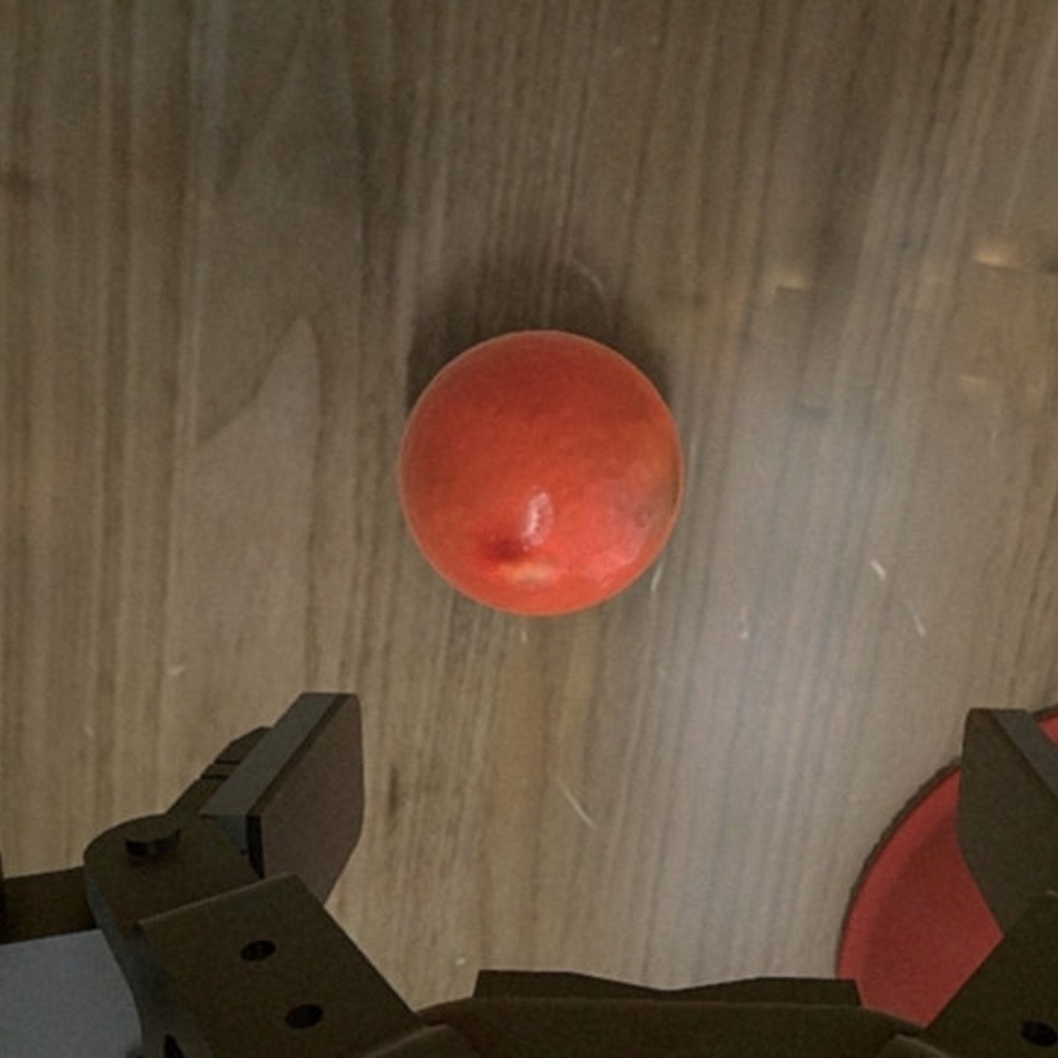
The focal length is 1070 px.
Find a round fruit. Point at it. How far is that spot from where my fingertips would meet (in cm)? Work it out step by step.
Where the fingertips would meet: pixel (661, 748), depth ~ 15.3 cm
Round fruit: pixel (577, 504), depth ~ 19.4 cm
Forward = object depth - fingertip depth = 19.4 - 15.3 = 4.1 cm
Right of the fingertips ~ -1.5 cm
Down from the fingertips ~ -3.6 cm
Distance = sqrt(forward**2 + right**2 + down**2) = sqrt(4.1**2 + (-1.5)**2 + (-3.6)**2) = 5.7 cm
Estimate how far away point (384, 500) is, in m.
0.253
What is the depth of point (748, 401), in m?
0.247
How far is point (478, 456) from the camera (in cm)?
19.4
